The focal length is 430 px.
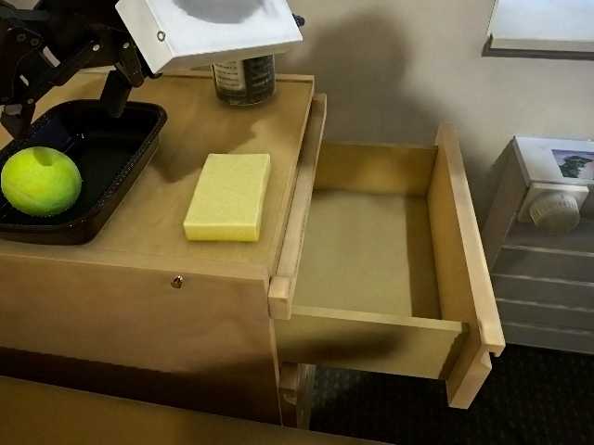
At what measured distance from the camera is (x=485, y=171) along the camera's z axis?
2.630 feet

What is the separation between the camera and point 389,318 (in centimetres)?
43.7

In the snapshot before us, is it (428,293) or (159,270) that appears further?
(428,293)

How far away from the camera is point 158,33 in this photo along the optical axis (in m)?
0.202

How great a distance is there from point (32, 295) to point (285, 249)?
25.9cm

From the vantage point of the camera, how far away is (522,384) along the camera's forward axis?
3.446 feet

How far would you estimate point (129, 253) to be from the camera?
0.387 metres

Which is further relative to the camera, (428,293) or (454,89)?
(454,89)

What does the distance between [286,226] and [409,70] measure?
0.394 meters

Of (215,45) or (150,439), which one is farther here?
(150,439)

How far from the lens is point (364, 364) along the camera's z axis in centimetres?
49.6

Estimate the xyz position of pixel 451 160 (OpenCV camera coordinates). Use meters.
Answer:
(0.212, -0.085, 0.588)

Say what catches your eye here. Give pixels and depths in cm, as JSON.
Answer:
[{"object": "sticker", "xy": [580, 166], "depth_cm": 66.9}, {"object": "yellow sponge", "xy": [231, 184], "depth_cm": 42.4}, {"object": "green ball", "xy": [34, 171], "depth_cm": 38.4}, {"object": "knob", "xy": [554, 211], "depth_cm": 62.7}]

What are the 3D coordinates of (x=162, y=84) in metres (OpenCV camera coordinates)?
(-0.200, -0.206, 0.639)

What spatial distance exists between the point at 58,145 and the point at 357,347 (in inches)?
16.47

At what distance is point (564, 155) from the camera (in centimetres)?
69.1

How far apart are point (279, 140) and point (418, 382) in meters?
0.797

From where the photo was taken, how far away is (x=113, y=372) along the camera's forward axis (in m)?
0.534
